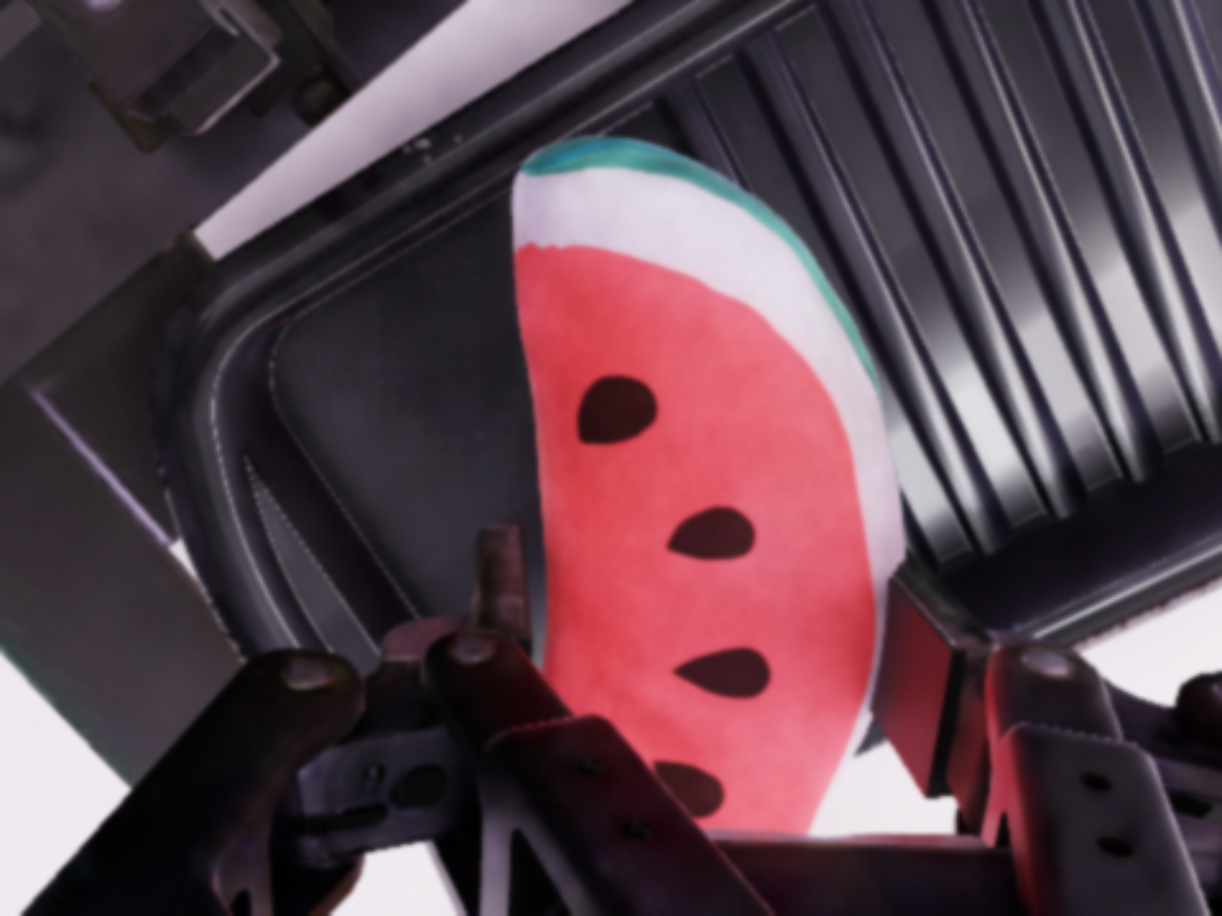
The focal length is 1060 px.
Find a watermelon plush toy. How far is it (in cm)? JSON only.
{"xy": [720, 427], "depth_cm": 13.7}
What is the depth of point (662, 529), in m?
0.14
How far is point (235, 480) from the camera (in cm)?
20.2
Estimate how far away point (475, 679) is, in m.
0.12
